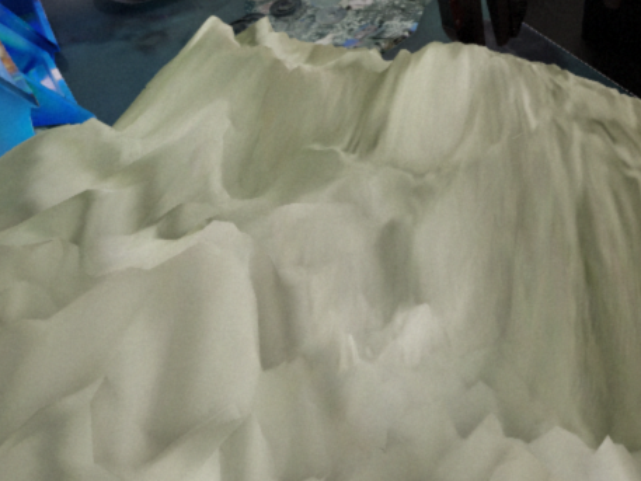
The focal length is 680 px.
From the look of it, the spot at pixel (504, 412) is 334 mm from the camera.
The spot at pixel (438, 160) is at a depth of 449 mm.
The spot at pixel (369, 450) appears at a camera distance of 299 mm.
The distance between the lens and the spot at pixel (540, 190) is 402 mm.
The estimated depth of the spot at pixel (633, 441) from the camera is 319 mm.
The camera's distance to the spot at pixel (481, 121) comes out to 443 mm.
A string stretched from the spot at pixel (602, 323) to the spot at pixel (369, 450) would measure 150 mm.
